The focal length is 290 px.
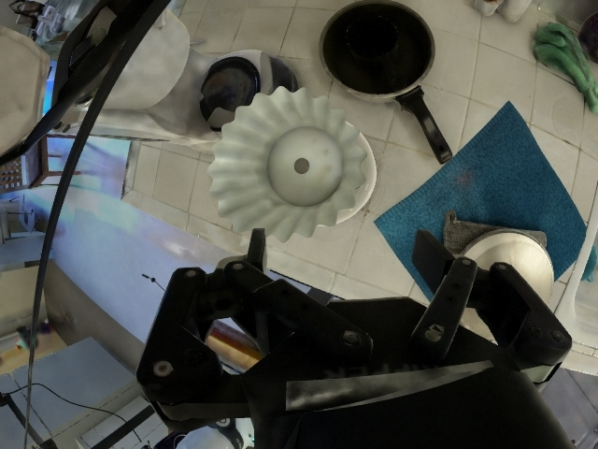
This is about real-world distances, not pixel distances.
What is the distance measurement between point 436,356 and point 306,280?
1.393 feet

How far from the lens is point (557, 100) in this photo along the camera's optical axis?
306 mm

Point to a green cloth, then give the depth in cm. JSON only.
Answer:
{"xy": [556, 47], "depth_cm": 27.4}

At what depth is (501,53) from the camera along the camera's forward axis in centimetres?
33.0

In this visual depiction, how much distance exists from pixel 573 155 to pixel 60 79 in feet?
2.530

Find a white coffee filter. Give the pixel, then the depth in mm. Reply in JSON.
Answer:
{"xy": [286, 121], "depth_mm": 292}

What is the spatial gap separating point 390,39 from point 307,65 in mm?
147

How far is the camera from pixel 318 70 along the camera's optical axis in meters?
0.437

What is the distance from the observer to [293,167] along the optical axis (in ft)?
1.026

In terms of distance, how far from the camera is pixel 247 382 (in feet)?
0.214

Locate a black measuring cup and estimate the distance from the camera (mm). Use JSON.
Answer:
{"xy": [367, 39], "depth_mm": 397}

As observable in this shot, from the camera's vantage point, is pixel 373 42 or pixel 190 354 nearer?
pixel 190 354

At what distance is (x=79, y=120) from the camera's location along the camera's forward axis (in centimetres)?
22.9

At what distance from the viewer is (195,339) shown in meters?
0.073

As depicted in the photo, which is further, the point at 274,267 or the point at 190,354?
the point at 274,267

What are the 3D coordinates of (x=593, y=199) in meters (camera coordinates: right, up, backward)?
(0.502, 0.042, -0.301)

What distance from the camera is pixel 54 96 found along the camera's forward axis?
0.254m

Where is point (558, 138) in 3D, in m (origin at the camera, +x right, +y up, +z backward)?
(0.423, 0.139, -0.316)

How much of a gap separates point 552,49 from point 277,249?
603 mm
